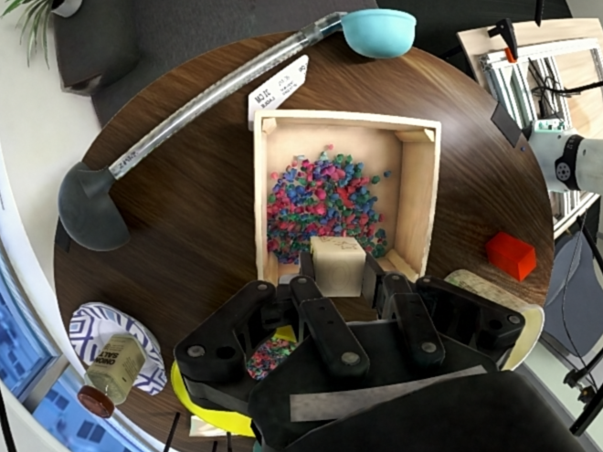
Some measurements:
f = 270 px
**Question:** How far away from the viewer does pixel (543, 290) sit?
**Answer:** Estimated at 30.9 cm.

**Question:** How far apart, point to point, are pixel (481, 19) and the teal scoop at (371, 37)?
**Answer:** It comes to 175.1 cm.

**Question:** Guess how far the potted plant at (71, 6) is from the lens.
**Answer:** About 41.7 cm from the camera.

